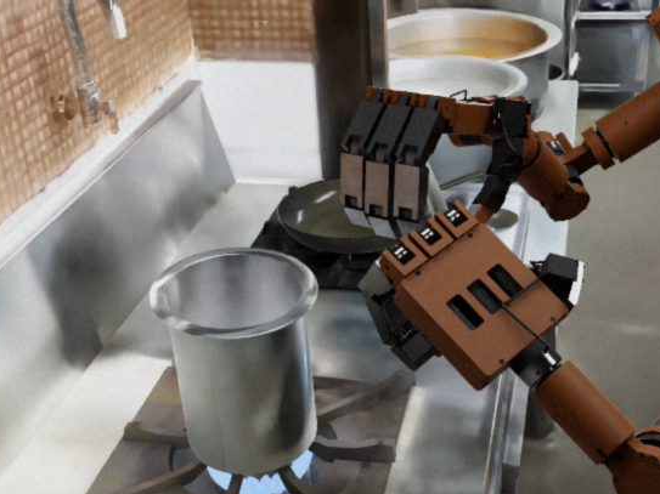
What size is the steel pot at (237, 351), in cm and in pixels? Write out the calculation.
True span ≈ 29.1 cm
Edge pixels: (233, 247), (233, 474)
Apparent span = 474 - 247 = 227 px
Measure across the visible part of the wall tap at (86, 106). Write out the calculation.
True span ≈ 7.5 cm
Edge pixels: (58, 111), (106, 104)
Apparent span = sqrt((106 - 58)^2 + (111 - 104)^2) = 49 px
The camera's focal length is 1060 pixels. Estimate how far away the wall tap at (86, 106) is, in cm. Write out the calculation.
Depth = focal length * true span / apparent span = 1060 * 7.5 / 49 = 162.2 cm
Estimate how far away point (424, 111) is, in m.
1.208
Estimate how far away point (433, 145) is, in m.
1.203
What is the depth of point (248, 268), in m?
1.389
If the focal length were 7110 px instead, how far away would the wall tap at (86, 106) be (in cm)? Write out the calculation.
Depth = focal length * true span / apparent span = 7110 * 7.5 / 49 = 1088.3 cm
